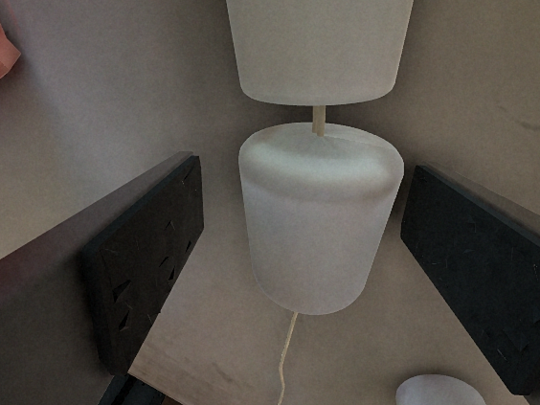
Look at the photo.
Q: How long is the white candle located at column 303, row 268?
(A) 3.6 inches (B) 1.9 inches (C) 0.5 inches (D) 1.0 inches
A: (B)
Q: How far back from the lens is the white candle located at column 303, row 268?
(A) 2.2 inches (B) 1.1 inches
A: (A)
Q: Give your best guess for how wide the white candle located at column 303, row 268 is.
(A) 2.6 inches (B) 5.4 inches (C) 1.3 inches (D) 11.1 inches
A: (C)
